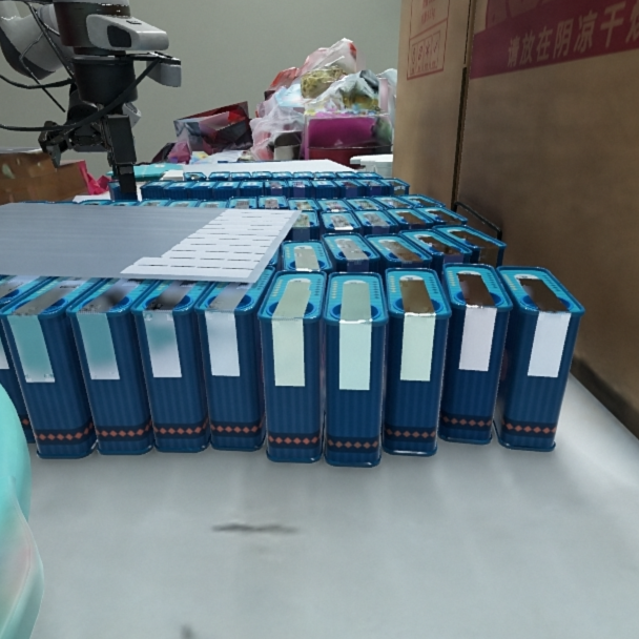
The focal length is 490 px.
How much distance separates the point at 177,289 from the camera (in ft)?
0.963

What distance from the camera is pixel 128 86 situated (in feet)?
2.097

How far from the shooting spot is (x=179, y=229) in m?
0.436

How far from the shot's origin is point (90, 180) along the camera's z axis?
71.12 inches

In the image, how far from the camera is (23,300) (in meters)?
0.281

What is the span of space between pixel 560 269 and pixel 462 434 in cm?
17.5

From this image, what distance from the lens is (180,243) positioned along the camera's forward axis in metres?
0.384

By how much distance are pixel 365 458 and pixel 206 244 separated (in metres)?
0.206

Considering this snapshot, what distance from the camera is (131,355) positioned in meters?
0.274

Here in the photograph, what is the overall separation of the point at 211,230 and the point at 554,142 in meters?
0.294

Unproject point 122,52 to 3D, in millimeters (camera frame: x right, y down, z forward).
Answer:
(-254, -345, 623)

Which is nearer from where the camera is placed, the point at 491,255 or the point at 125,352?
the point at 125,352

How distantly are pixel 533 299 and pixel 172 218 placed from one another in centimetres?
35.0

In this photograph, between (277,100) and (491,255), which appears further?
(277,100)

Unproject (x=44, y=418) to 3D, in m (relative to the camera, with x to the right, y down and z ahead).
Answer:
(-0.159, 0.058, 0.283)

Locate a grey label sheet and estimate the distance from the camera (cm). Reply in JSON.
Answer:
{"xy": [211, 253], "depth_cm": 35.5}

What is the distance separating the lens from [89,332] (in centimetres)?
26.4
